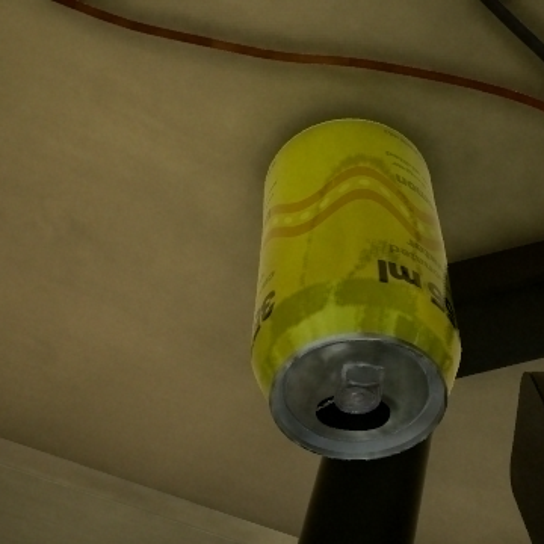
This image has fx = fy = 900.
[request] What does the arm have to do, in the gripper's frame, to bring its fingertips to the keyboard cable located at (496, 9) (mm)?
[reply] right 83 millimeters; up 36 millimeters; forward 188 millimeters
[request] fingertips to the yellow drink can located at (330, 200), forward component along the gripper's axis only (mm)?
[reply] 148 millimeters
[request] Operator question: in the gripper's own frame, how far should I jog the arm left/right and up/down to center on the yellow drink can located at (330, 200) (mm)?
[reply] right 24 millimeters; down 20 millimeters
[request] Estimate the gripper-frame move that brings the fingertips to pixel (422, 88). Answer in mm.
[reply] right 62 millimeters; up 5 millimeters; forward 206 millimeters
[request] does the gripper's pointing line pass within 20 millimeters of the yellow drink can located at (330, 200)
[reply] nope
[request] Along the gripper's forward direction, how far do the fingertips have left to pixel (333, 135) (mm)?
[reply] 189 millimeters
